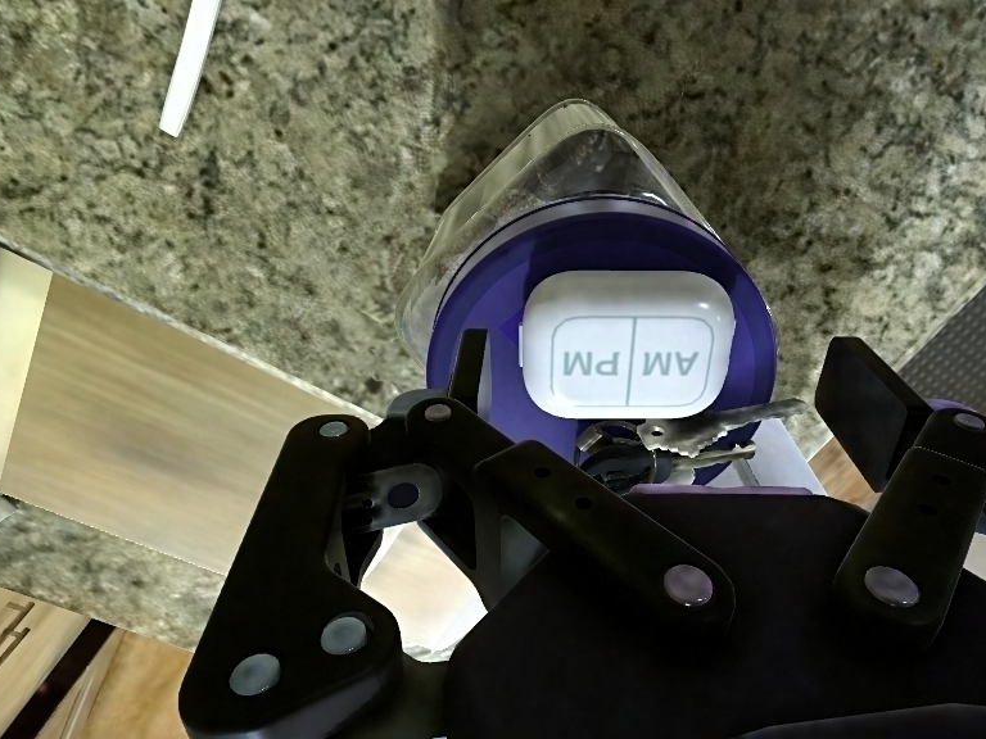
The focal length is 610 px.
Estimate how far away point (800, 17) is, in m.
0.299
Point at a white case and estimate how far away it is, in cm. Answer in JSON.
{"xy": [564, 354], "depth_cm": 16.6}
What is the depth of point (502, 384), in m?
0.195
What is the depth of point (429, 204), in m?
0.339
